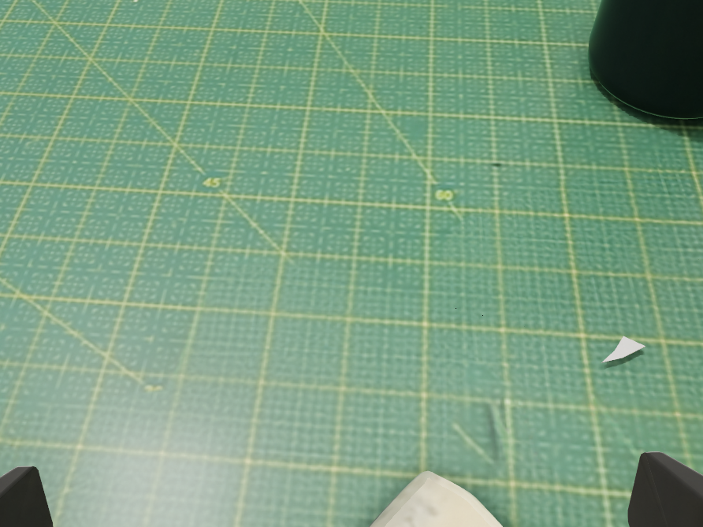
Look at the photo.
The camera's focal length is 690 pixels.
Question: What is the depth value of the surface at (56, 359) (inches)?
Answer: I'd estimate 8.7 inches.

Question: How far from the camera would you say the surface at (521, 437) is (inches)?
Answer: The camera is 8.2 inches from the surface at (521, 437).

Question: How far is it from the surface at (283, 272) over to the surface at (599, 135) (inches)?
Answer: They're about 5.5 inches apart.

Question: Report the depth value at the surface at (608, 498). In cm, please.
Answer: It's about 19.7 centimetres away.

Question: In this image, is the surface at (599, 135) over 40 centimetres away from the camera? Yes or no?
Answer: No

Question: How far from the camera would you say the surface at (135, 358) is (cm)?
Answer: The depth is 22.2 centimetres.

